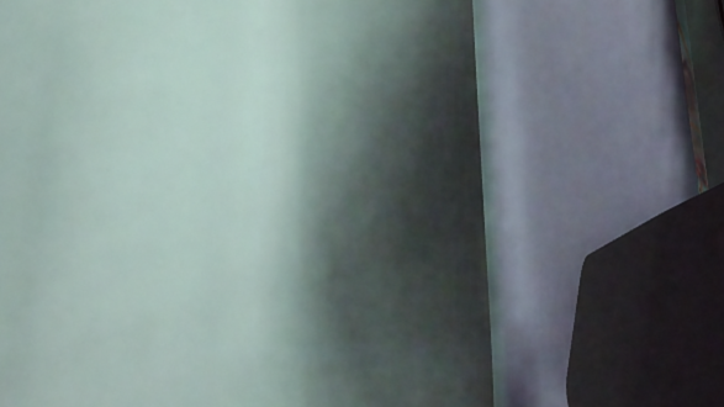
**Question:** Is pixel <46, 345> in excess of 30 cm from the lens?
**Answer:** No.

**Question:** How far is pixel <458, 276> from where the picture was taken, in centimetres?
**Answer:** Approximately 17.2 cm.

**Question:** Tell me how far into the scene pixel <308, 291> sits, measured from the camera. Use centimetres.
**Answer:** Approximately 17.2 cm.

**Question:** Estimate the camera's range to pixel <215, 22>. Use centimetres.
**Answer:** Approximately 19.0 cm.

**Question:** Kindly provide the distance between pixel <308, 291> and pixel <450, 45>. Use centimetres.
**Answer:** Approximately 4.3 cm.

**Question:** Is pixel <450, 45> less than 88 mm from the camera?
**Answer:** No.

